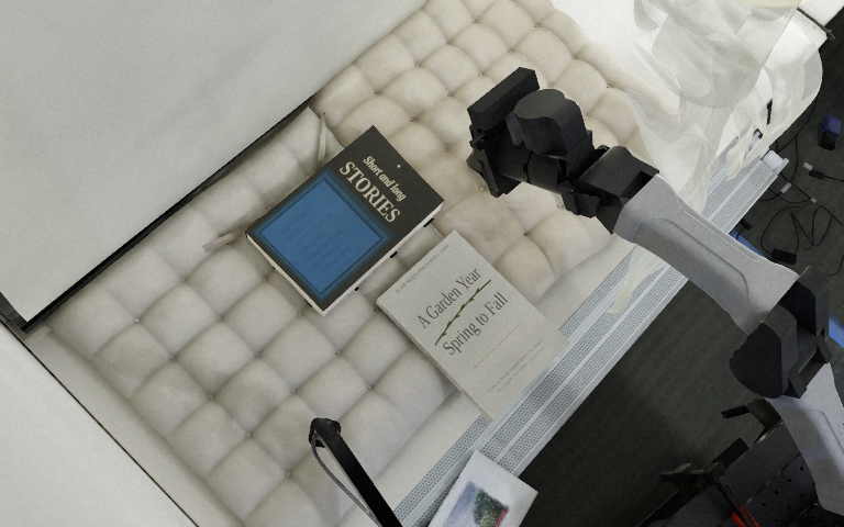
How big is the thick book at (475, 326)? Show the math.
True span ~ 20.4 cm
Endpoints: (415, 265), (530, 382)
Span in pixels = sqrt((530 - 415)**2 + (382 - 265)**2) = 164 px
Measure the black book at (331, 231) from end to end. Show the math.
True span ~ 21.9 cm
Endpoints: (283, 276), (407, 163)
Span in pixels = sqrt((407 - 283)**2 + (276 - 163)**2) = 168 px
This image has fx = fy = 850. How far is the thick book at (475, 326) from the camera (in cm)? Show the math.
Depth = focal length * true span / span in pixels = 850 * 20.4 / 164 = 105.7 cm
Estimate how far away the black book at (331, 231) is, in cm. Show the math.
Depth = focal length * true span / span in pixels = 850 * 21.9 / 168 = 110.8 cm
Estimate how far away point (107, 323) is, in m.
1.019
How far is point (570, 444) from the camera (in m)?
1.889
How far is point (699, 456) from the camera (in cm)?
192.5
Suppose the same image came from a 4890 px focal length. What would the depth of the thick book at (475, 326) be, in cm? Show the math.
Depth = focal length * true span / span in pixels = 4890 * 20.4 / 164 = 608.3 cm
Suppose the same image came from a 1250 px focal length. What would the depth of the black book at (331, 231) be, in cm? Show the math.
Depth = focal length * true span / span in pixels = 1250 * 21.9 / 168 = 162.9 cm
